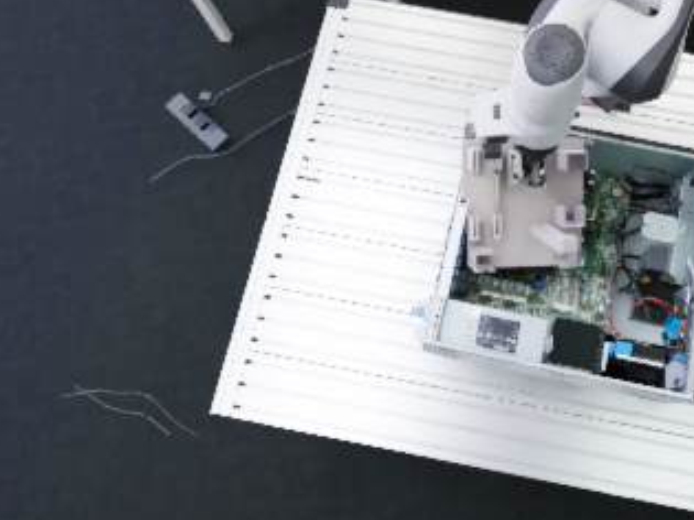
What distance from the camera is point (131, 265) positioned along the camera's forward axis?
2.185 metres

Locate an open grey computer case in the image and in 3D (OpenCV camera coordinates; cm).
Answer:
(644,358), at (47.2, 15.6, 96.2)

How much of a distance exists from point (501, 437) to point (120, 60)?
188.5cm

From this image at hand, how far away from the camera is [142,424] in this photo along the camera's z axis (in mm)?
2064

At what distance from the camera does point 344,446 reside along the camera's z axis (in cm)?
193.6

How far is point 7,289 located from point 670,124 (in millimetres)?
1988

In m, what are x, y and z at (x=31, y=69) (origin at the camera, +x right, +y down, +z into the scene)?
(-1.025, -0.650, 2.414)

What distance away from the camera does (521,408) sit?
1126 mm

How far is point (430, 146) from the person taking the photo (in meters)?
1.267

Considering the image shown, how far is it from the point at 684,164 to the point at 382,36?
66.4 cm

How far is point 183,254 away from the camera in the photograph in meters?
2.161

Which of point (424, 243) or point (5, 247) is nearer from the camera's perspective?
point (424, 243)

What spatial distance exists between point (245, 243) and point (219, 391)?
37.17 inches

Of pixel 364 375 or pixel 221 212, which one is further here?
pixel 221 212

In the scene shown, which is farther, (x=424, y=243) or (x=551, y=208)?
(x=424, y=243)

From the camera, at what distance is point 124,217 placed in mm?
2227

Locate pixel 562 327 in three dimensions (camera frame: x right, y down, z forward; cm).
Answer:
(34.5, 10.7, 98.8)

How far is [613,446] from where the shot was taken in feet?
3.547
